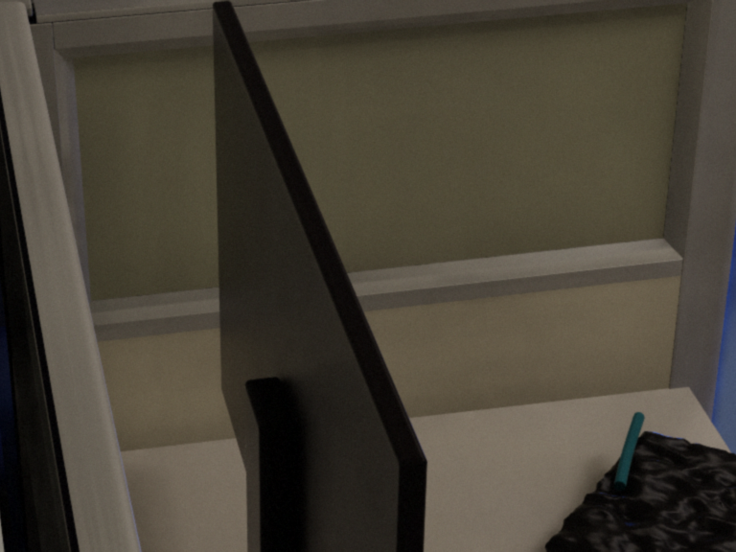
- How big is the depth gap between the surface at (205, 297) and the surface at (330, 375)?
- 0.56 m
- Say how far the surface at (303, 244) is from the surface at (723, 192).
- 0.67 m
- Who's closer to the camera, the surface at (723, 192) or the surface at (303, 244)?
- The surface at (303, 244)
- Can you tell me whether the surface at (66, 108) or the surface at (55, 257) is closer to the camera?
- The surface at (55, 257)
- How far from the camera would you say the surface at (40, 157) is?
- 1.36 m
